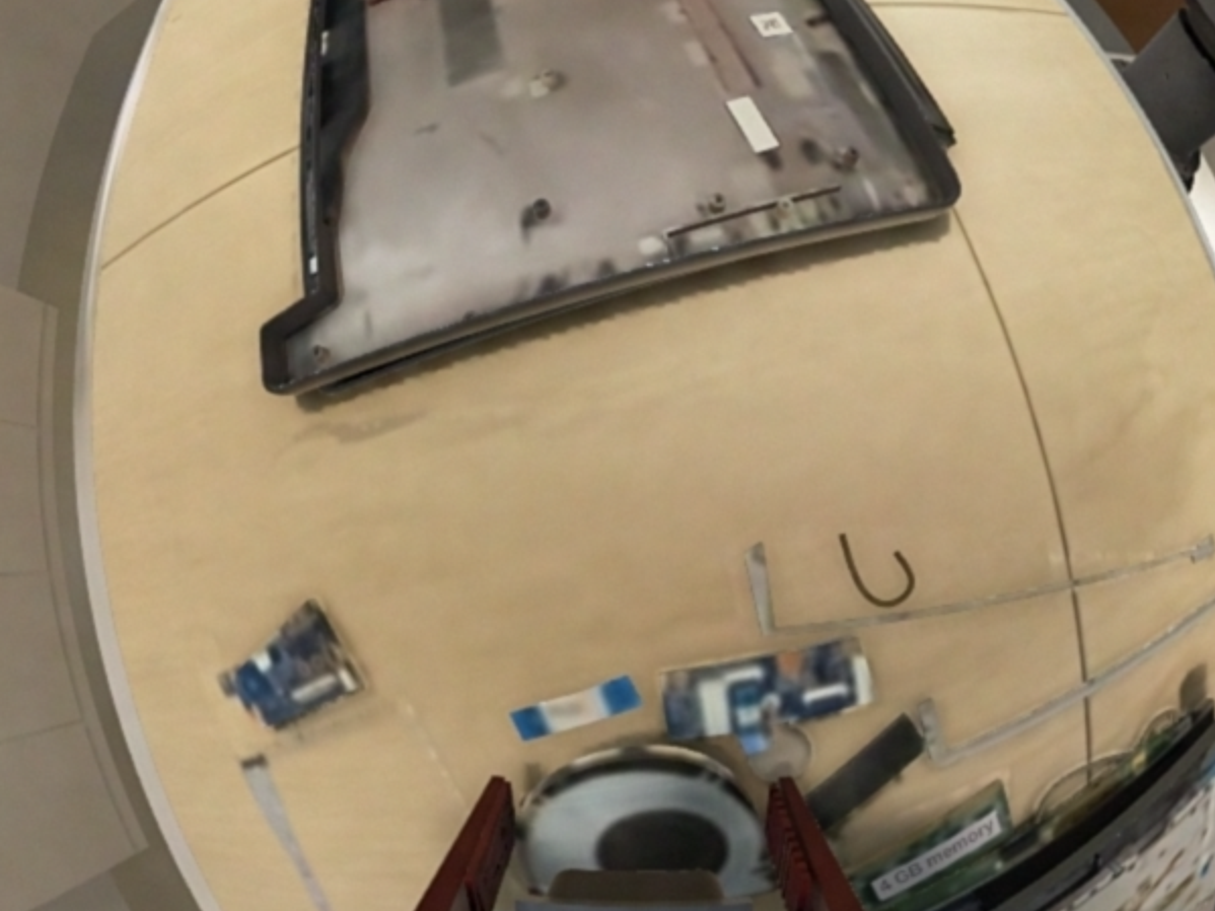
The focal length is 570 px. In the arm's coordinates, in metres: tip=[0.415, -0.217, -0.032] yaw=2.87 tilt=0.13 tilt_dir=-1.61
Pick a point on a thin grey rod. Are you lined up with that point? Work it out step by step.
Thin grey rod: pixel (765, 603)
Spot straight below the gripper: (643, 789)
Gap right in the picture ≈ 0.037 m
Gap up in the picture ≈ 0.060 m
Picture right, in the arm's axes = (cos(yaw), sin(yaw)) = (cos(2.87), sin(2.87)) = (-0.963, 0.268)
Picture up, in the arm's axes = (-sin(yaw), cos(yaw)) = (-0.268, -0.963)
Move = gap right × picture right + gap up × picture up = 0.037 × (-0.963, 0.268) + 0.060 × (-0.268, -0.963) = (-0.052, -0.048) m
New position = tip + move = (0.415, -0.217) + (-0.052, -0.048) = (0.363, -0.265) m
Length of the move = √((-0.052)² + (-0.048)²) = 0.071 m
Lined up (within 0.02 m)? 0.071 ≥ 0.02, so no
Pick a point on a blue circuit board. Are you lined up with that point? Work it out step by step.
Blue circuit board: pixel (733, 705)
Spot straight below the gripper: (643, 789)
Gap right in the picture ≈ 0.027 m
Gap up in the picture ≈ 0.028 m
Picture right, in the arm's axes = (cos(yaw), sin(yaw)) = (cos(2.87), sin(2.87)) = (-0.963, 0.268)
Picture up, in the arm's axes = (-sin(yaw), cos(yaw)) = (-0.268, -0.963)
Move = gap right × picture right + gap up × picture up = 0.027 × (-0.963, 0.268) + 0.028 × (-0.268, -0.963) = (-0.034, -0.020) m
New position = tip + move = (0.415, -0.217) + (-0.034, -0.020) = (0.381, -0.237) m
Length of the move = √((-0.034)² + (-0.020)²) = 0.039 m
Lined up (within 0.02 m)? 0.039 ≥ 0.02, so no
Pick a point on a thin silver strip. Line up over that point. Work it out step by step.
Thin silver strip: pixel (1057, 705)
Spot straight below the gripper: (643, 789)
Gap right in the picture ≈ 0.151 m
Gap up in the picture ≈ 0.010 m
Picture right, in the arm's axes = (cos(yaw), sin(yaw)) = (cos(2.87), sin(2.87)) = (-0.963, 0.268)
Picture up, in the arm's axes = (-sin(yaw), cos(yaw)) = (-0.268, -0.963)
Move = gap right × picture right + gap up × picture up = 0.151 × (-0.963, 0.268) + 0.010 × (-0.268, -0.963) = (-0.148, 0.031) m
New position = tip + move = (0.415, -0.217) + (-0.148, 0.031) = (0.267, -0.186) m
Length of the move = √((-0.148)² + 0.031²) = 0.151 m
Lined up to begin with (within 0.02 m)? 0.151 ≥ 0.02, so no
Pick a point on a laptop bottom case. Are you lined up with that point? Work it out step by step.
Laptop bottom case: pixel (674, 37)
Spot straight below the gripper: (643, 789)
Gap right in the picture ≈ 0.013 m
Gap up in the picture ≈ 0.264 m
Picture right, in the arm's axes = (cos(yaw), sin(yaw)) = (cos(2.87), sin(2.87)) = (-0.963, 0.268)
Picture up, in the arm's axes = (-sin(yaw), cos(yaw)) = (-0.268, -0.963)
Move = gap right × picture right + gap up × picture up = 0.013 × (-0.963, 0.268) + 0.264 × (-0.268, -0.963) = (-0.083, -0.251) m
New position = tip + move = (0.415, -0.217) + (-0.083, -0.251) = (0.332, -0.468) m
Length of the move = √((-0.083)² + (-0.251)²) = 0.264 m
Lined up (within 0.02 m)? 0.264 ≥ 0.02, so no
